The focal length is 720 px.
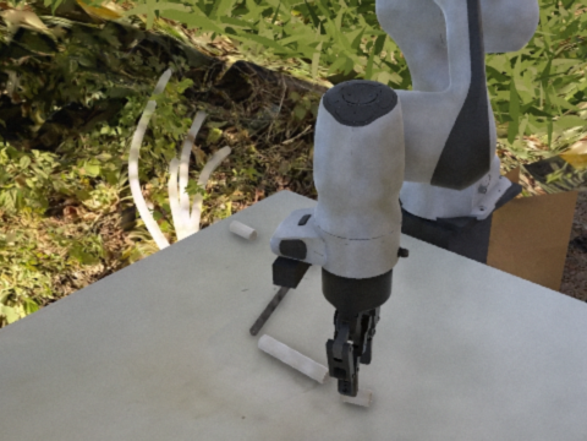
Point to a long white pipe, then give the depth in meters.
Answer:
(319, 373), 0.876 meters

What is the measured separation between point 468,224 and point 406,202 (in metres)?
0.115

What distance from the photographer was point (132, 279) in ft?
3.591

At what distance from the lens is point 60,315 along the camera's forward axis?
3.359ft

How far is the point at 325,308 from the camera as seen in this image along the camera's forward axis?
101.8cm

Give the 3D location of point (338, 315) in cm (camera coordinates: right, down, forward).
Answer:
(4.7, 9.9, 75.2)

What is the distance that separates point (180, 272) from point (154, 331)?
0.465ft

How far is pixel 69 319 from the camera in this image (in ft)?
3.333

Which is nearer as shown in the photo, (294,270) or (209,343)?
(294,270)

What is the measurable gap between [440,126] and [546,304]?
1.393ft

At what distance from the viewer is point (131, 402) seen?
87.0cm

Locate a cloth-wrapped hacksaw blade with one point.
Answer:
[256,325]

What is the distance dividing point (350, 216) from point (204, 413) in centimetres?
32.6

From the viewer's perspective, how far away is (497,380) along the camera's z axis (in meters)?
0.878

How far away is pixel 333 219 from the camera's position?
2.265ft

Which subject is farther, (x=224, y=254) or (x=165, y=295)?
(x=224, y=254)

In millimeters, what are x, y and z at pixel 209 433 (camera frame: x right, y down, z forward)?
(-95, 241, 822)

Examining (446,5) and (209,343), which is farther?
(209,343)

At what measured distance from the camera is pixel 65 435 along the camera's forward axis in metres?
0.828
